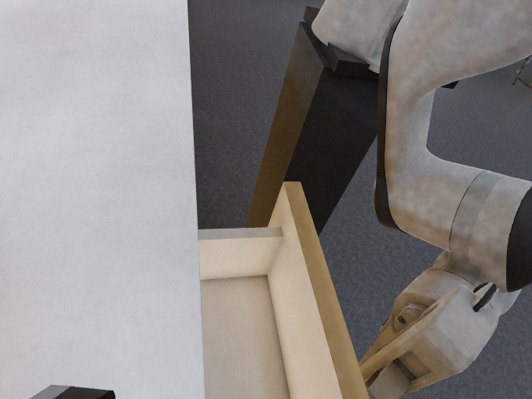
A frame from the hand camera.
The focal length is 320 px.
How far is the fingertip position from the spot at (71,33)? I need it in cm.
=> Approximately 40.9 centimetres
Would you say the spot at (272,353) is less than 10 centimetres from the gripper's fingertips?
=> No
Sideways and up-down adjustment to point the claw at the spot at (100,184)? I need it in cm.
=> Left: 12.8 centimetres; up: 8.0 centimetres
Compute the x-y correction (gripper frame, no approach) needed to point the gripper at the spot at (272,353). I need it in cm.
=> Left: 1.3 centimetres; down: 7.9 centimetres
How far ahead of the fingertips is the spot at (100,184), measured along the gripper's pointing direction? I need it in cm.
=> Approximately 13.7 centimetres
